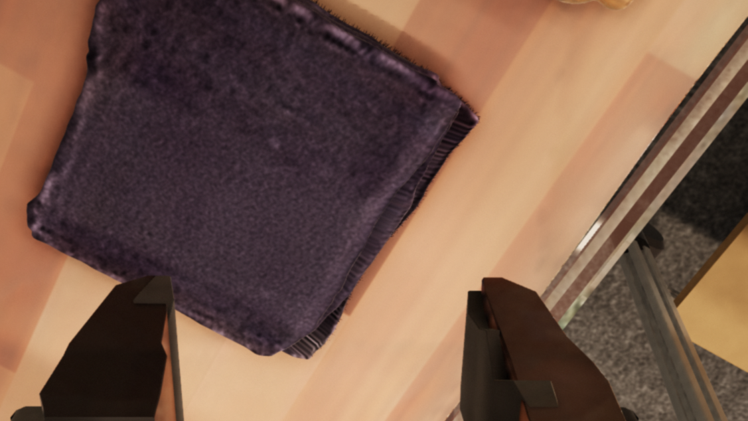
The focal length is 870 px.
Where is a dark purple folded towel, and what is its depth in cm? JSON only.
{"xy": [315, 121], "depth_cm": 23.7}
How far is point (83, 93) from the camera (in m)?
0.245
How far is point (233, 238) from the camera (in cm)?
25.5
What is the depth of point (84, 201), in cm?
25.7
